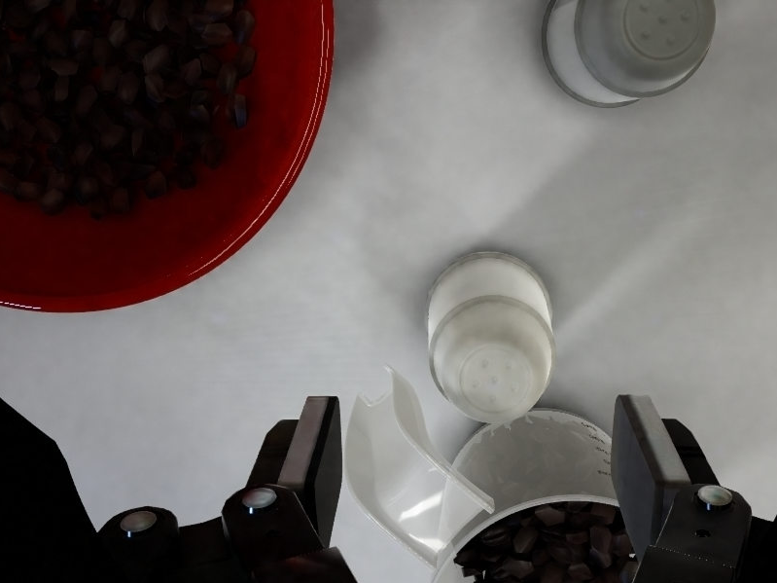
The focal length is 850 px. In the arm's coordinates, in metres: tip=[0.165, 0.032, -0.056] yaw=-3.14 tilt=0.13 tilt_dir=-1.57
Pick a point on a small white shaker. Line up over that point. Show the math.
Small white shaker: pixel (476, 333)
Where the gripper would land: (472, 363)
Gap right in the image ≈ 0.001 m
Gap up in the image ≈ 0.008 m
Image right, in the arm's axes = (cos(yaw), sin(yaw)) = (cos(-3.14), sin(-3.14)) = (-1.000, -0.002)
Image up, in the arm's axes = (-sin(yaw), cos(yaw)) = (0.002, -1.000)
Move = gap right * image right + gap up * image up = 0.001 * (-1.000, -0.002) + 0.008 * (0.002, -1.000) = (-0.001, -0.008) m
Goal = tip + move = (0.165, 0.032) + (-0.001, -0.008) = (0.164, 0.024) m
Length of the move = sqrt((-0.001)^2 + (-0.008)^2) = 0.008 m
Lined up before moving (within 0.02 m)? 0.008 < 0.02, so yes
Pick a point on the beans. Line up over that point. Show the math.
Beans: pixel (69, 171)
Where the gripper would land: (472, 363)
Gap right in the image ≈ -0.130 m
Gap up in the image ≈ 0.046 m
Image right, in the arm's axes = (cos(yaw), sin(yaw)) = (cos(-3.14), sin(-3.14)) = (-1.000, -0.002)
Image up, in the arm's axes = (-sin(yaw), cos(yaw)) = (0.002, -1.000)
Move = gap right * image right + gap up * image up = -0.130 * (-1.000, -0.002) + 0.046 * (0.002, -1.000) = (0.130, -0.046) m
Goal = tip + move = (0.165, 0.032) + (0.130, -0.046) = (0.295, -0.014) m
Length of the move = sqrt(0.130^2 + (-0.046)^2) = 0.138 m
Lined up before moving (within 0.02 m)? 0.138 >= 0.02, so no
